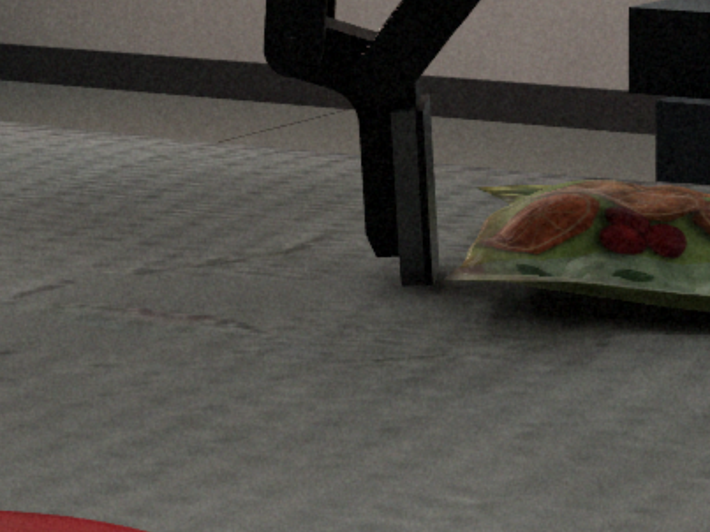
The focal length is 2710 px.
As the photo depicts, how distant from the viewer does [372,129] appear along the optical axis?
55.8 cm

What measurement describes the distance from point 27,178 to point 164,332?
0.176m

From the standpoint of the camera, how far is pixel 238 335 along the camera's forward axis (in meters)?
0.523

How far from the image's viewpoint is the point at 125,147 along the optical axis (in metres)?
0.739

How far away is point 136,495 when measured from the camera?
16.60 inches

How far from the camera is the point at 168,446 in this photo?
1.471 feet

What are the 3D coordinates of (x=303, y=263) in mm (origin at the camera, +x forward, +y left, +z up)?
(587, 11, 1)

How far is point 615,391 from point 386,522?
0.084 meters

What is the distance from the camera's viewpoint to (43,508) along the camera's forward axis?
0.417 metres

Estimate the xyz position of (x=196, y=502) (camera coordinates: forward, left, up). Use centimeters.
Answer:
(41.7, 2.4, -3.6)

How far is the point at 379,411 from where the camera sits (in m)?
0.467

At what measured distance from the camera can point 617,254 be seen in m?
0.535

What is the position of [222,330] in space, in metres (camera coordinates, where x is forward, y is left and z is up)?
(0.528, 0.025, -0.012)

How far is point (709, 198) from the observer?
55.6 cm
